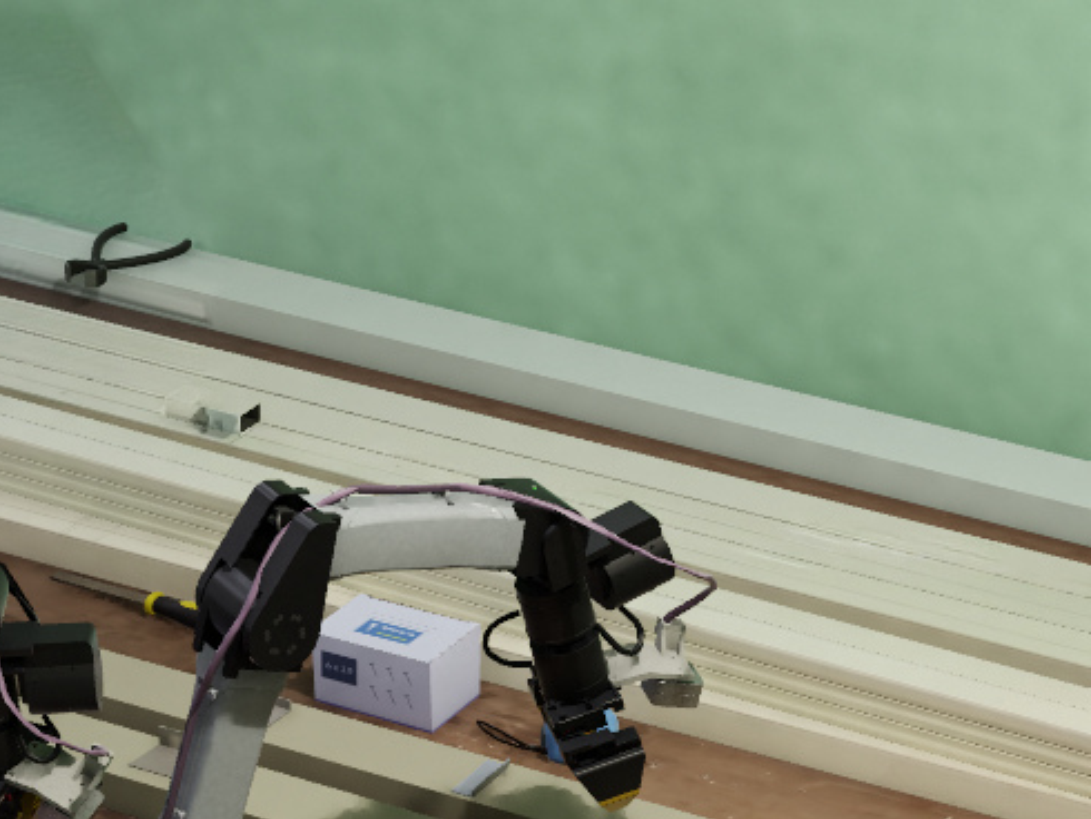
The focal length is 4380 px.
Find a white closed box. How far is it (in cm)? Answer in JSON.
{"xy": [397, 642], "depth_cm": 397.7}
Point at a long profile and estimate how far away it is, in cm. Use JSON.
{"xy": [368, 326], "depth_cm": 470.9}
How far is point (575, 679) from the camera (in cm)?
353.6
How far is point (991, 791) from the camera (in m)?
3.826
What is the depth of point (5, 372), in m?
4.611
